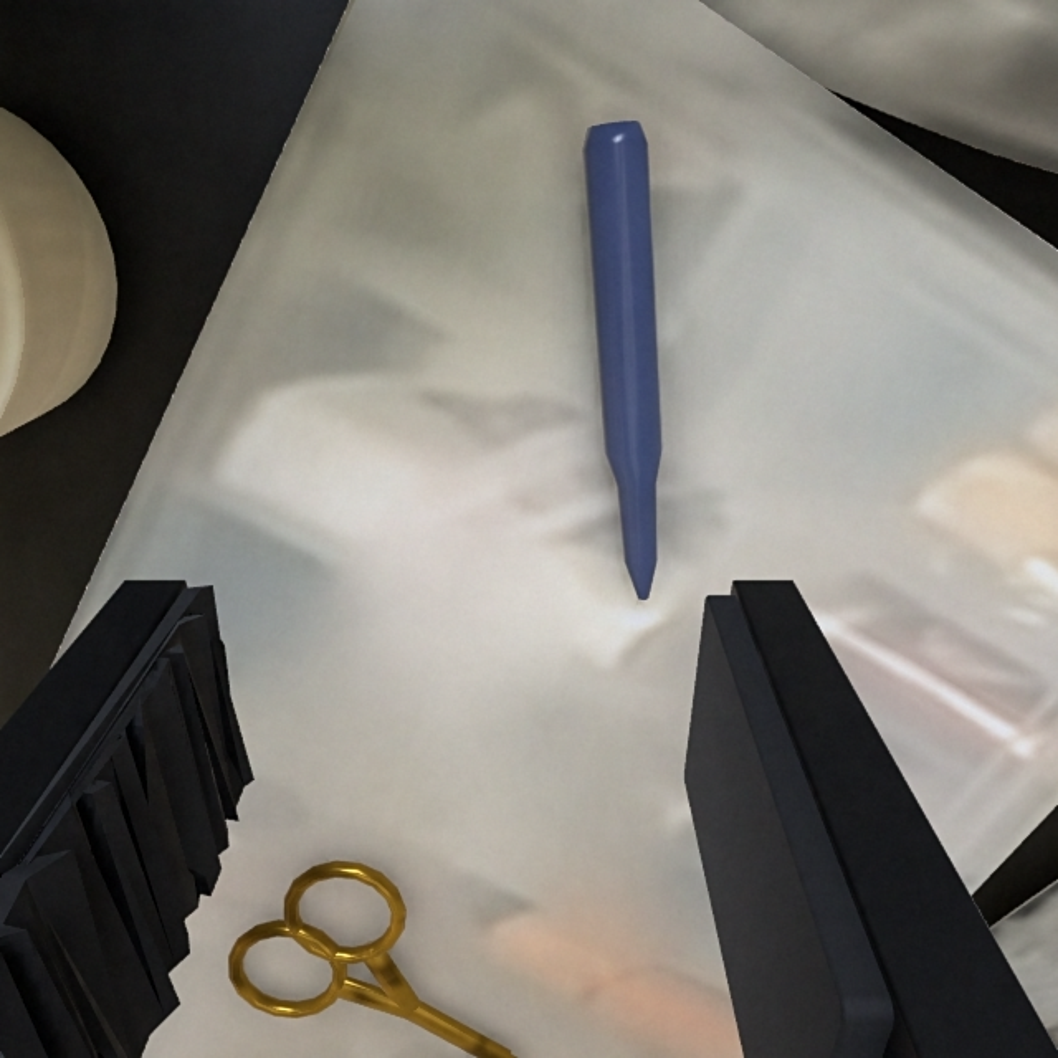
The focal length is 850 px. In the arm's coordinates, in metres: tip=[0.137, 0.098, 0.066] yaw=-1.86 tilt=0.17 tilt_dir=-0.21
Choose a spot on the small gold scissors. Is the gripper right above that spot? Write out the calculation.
Small gold scissors: at (404, 1002)
Where the gripper would land: (492, 522)
Error right in the picture ≈ -0.020 m
Error up in the picture ≈ -0.110 m
Picture right, in the arm's axes = (cos(yaw), sin(yaw)) = (cos(-1.86), sin(-1.86)) = (-0.285, -0.958)
Picture up, in the arm's axes = (-sin(yaw), cos(yaw)) = (0.958, -0.285)
Move = error right · picture right + error up · picture up = -0.020 · (-0.285, -0.958) + (-0.110) · (0.958, -0.285) = (-0.100, 0.051) m
Target = tip + move = (0.137, 0.098) + (-0.100, 0.051) = (0.037, 0.149) m
Distance to move = √((-0.100)² + 0.051²) = 0.112 m
Lined up (within 0.02 m)? 0.112 ≥ 0.02, so no
